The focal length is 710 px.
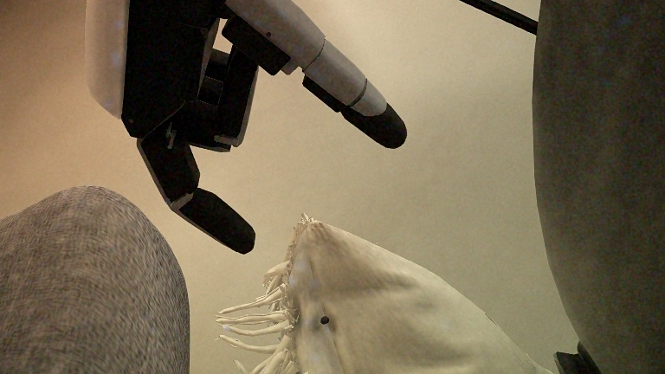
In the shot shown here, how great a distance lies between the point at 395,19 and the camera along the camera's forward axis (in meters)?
1.173

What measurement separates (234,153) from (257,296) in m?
0.304

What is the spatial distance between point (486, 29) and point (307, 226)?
0.772 m

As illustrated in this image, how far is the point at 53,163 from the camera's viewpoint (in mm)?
1422

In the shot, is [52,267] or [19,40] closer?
[52,267]

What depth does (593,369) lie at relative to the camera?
0.327 meters

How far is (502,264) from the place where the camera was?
78.5 cm

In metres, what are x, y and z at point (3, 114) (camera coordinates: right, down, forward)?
(-0.782, -0.172, 1.689)

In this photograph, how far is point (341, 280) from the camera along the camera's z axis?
1.111ft

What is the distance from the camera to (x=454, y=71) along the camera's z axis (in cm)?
102.3

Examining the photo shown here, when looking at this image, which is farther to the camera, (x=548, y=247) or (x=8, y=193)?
(x=8, y=193)

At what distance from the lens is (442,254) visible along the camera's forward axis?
83.2 cm

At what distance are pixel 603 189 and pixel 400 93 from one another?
873mm

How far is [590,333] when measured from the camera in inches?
9.84

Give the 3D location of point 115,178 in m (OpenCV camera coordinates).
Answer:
(-0.390, -0.015, 1.275)

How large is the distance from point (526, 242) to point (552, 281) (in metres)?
0.059

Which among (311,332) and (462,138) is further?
(462,138)
